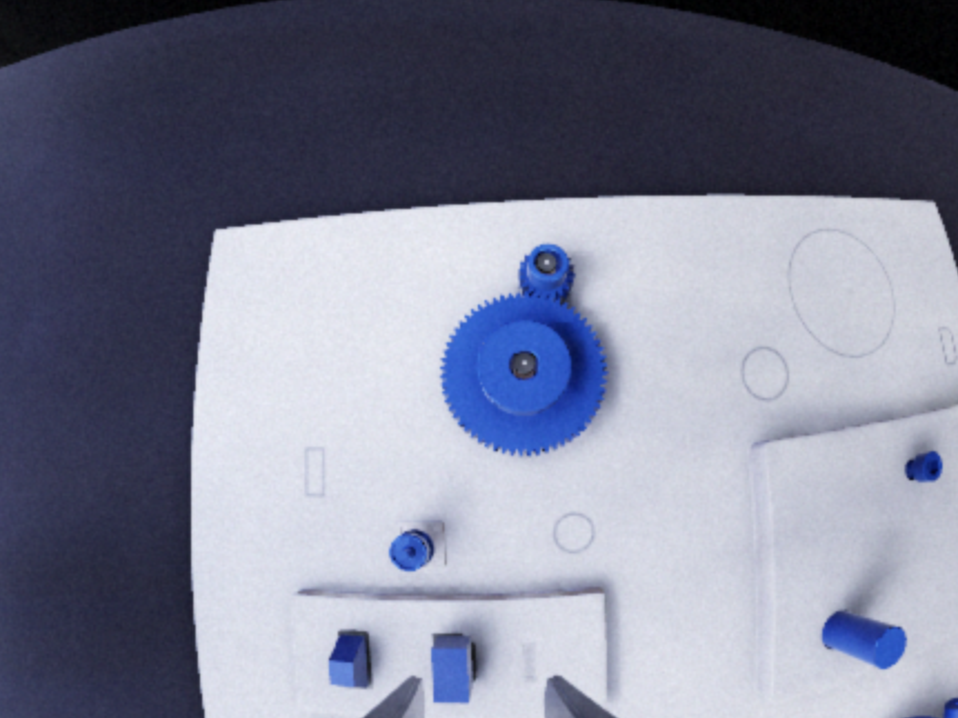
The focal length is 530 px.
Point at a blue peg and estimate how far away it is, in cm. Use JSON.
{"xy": [867, 647], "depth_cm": 12.0}
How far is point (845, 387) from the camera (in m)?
0.191
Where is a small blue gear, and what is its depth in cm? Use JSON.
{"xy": [561, 283], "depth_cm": 20.1}
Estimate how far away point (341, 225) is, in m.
0.230
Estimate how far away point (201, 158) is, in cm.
25.9
